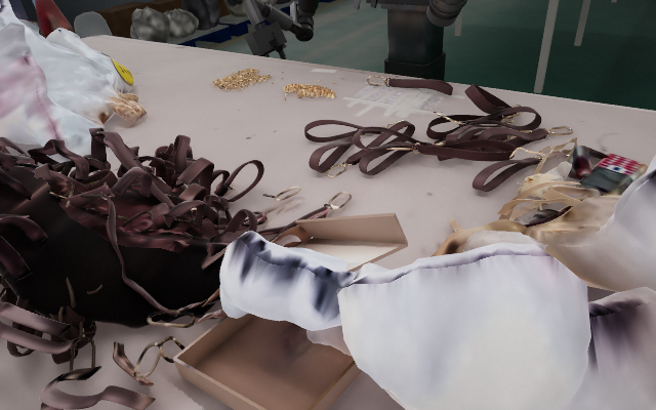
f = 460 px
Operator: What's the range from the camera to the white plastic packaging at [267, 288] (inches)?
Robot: Approx. 15.8 in
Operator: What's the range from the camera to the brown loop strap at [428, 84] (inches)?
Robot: Approx. 41.0 in
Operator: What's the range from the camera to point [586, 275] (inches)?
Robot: Approx. 17.1 in
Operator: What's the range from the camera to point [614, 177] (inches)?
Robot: Approx. 26.8 in
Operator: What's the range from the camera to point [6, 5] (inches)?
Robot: Approx. 38.2 in
